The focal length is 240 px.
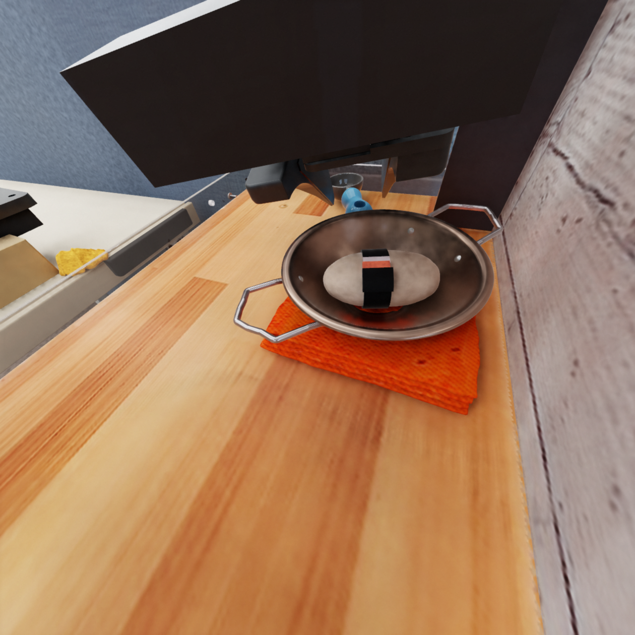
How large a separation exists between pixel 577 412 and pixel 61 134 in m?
0.69

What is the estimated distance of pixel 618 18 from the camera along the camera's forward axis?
0.337ft

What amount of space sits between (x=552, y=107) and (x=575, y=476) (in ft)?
0.63

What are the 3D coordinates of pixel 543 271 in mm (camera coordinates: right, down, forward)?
(104, -21, 112)

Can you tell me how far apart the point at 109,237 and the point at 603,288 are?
42.3 centimetres

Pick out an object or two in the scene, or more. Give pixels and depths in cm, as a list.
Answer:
- rice ball (374, 277): 11.6 cm
- silver metal container (301, 282): 13.1 cm

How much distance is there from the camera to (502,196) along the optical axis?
0.18 metres

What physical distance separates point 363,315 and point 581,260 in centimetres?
8.8

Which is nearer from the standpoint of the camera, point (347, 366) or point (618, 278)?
point (618, 278)

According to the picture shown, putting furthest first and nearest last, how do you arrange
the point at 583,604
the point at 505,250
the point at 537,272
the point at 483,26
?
the point at 505,250 > the point at 537,272 > the point at 583,604 > the point at 483,26

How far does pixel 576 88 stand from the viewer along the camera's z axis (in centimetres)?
12.2

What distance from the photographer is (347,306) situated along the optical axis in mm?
142

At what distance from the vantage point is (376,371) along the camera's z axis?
11.6 cm

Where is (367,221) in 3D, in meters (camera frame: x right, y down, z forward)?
(0.032, -0.062, 0.157)

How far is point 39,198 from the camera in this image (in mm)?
408

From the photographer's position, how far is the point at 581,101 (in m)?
0.12

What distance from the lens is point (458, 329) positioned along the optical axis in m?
0.12

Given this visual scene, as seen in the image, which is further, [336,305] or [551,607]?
[336,305]
